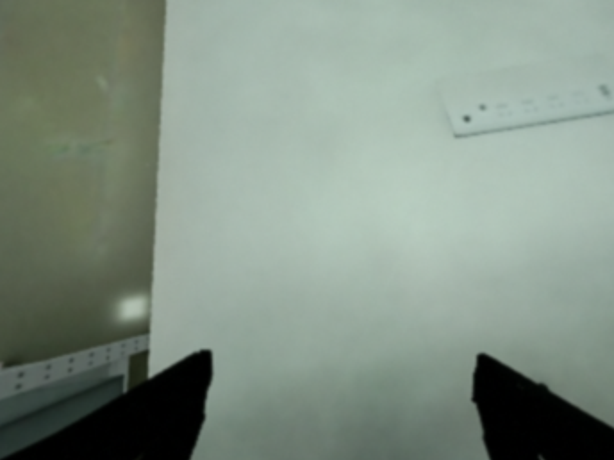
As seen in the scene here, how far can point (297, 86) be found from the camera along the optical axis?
0.429 metres

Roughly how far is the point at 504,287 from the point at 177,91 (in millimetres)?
575

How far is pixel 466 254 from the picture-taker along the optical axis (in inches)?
13.87

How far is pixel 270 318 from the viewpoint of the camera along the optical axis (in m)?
0.373

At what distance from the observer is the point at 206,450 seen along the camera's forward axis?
0.359m

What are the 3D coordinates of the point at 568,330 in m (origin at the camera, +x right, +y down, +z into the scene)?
(0.321, 0.118, 0.323)

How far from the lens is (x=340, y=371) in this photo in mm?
352

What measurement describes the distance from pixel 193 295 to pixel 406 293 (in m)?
0.275

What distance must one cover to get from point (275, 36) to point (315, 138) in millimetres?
224

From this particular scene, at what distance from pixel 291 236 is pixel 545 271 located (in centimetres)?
33.6

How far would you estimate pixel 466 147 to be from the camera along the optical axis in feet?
1.231

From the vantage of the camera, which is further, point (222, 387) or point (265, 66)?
point (265, 66)

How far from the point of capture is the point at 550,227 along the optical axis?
1.124ft

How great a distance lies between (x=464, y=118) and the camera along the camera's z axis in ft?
1.251

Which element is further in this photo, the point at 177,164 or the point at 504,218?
the point at 177,164

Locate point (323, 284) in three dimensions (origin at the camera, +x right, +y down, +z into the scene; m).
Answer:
(0.027, 0.064, 0.371)
